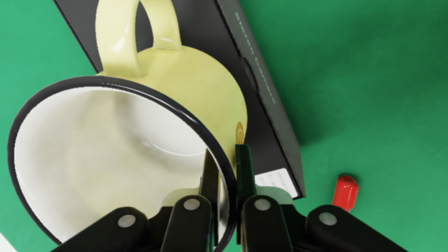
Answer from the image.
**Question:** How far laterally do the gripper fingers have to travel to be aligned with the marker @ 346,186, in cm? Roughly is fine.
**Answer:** 11 right

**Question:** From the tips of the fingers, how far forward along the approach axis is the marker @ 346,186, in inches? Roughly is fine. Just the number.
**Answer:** 4

